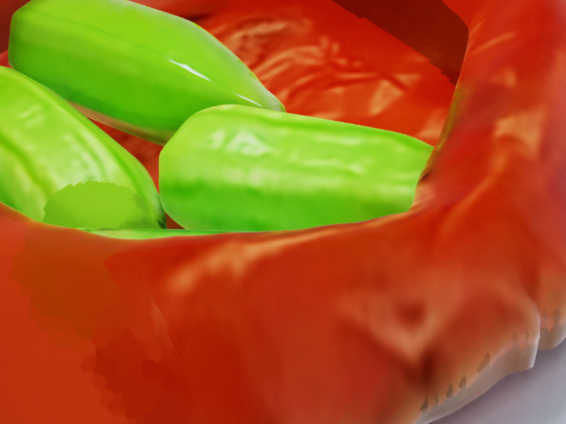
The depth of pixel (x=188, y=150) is 32.6 centimeters.
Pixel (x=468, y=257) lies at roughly 25.1 centimeters from the camera.
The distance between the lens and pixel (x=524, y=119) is 27.1 centimeters.
